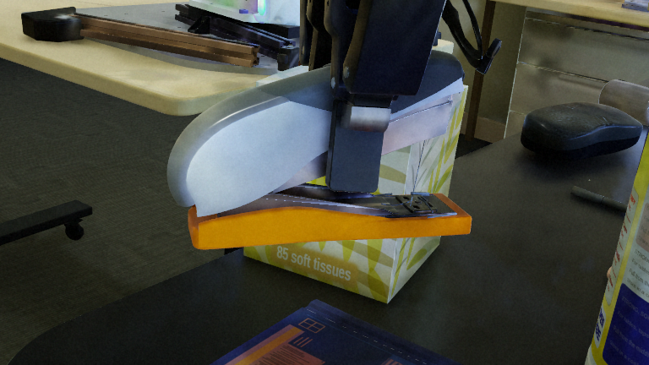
Which is further into the scene, the stapler at column 217, row 157 or the black angular block at column 62, row 27?
Answer: the black angular block
How far is the eyeglass case at column 559, row 141 from me, looking through this camera? A rough figure will do.
Answer: 30in
depth from camera for point column 126, row 34
A rough figure will do.
Answer: 38in
Guess how far point column 414, row 46 is from the lens. A rough figure will do.
Answer: 10in
Tell which is farther away: point column 302, row 157 or point column 625, row 167.
Answer: point column 625, row 167
